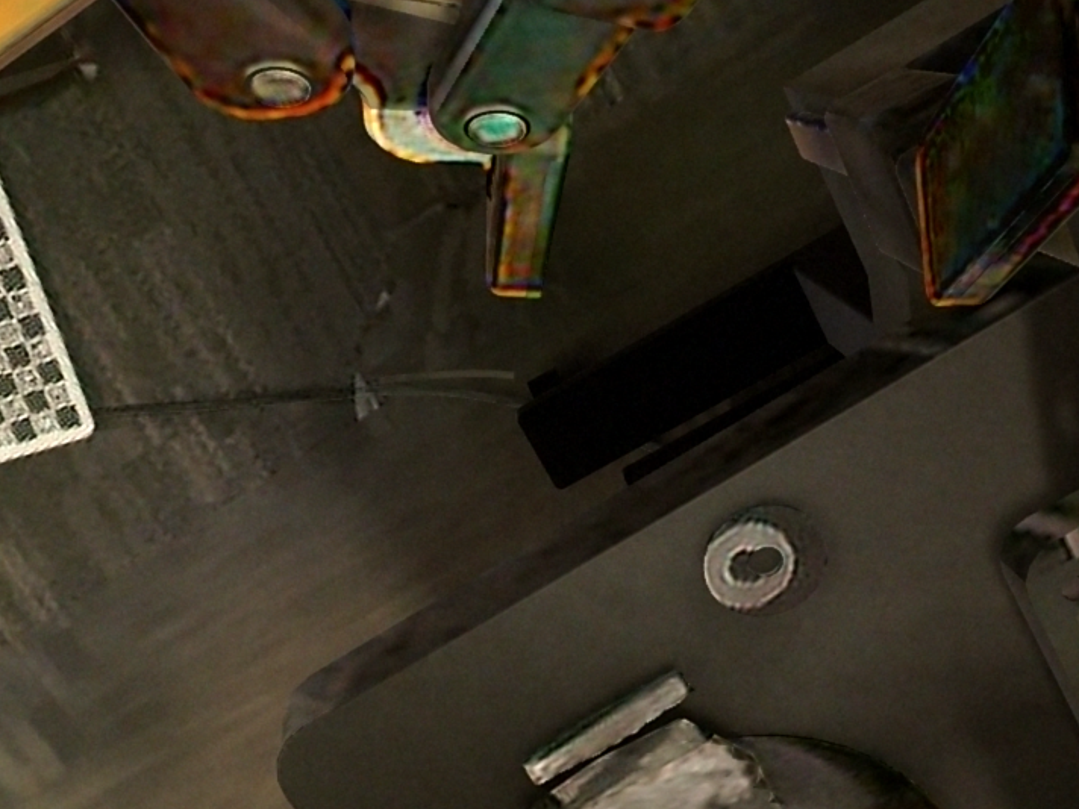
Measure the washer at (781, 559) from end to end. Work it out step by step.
True size: about 2.6 cm
Opposite edges: (703, 559), (827, 559)
Size in pixels = 827 - 703 = 124 px
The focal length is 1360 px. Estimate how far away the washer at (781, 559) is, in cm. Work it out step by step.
Depth = focal length * true size / size in pixels = 1360 * 2.6 / 124 = 28.5 cm
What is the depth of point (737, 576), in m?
0.283
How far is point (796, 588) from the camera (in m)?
0.284
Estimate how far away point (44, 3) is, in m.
0.221
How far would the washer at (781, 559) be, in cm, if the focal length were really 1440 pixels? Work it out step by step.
Depth = focal length * true size / size in pixels = 1440 * 2.6 / 124 = 30.2 cm
